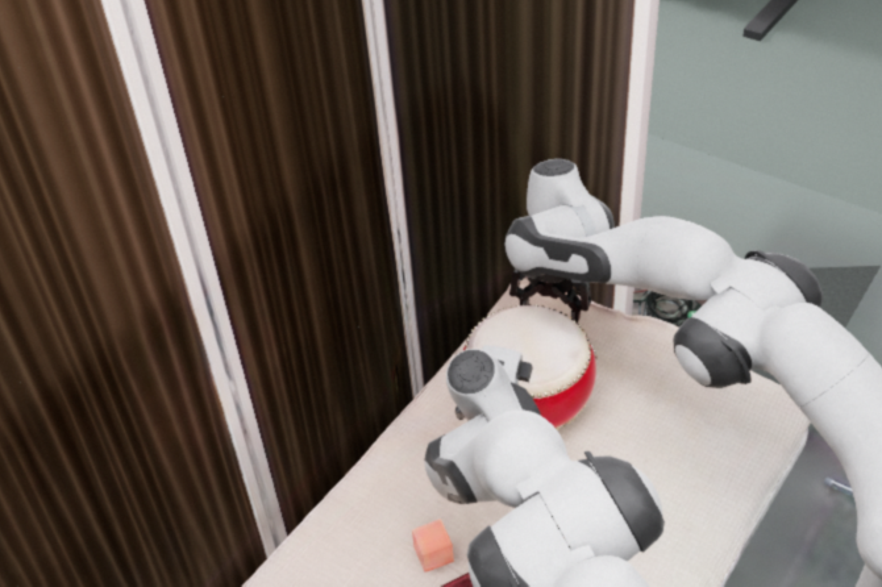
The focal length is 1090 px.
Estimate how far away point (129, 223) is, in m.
1.566
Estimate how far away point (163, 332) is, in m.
1.716
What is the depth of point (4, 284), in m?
1.434
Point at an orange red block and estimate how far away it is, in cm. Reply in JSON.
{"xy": [425, 544], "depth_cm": 168.2}
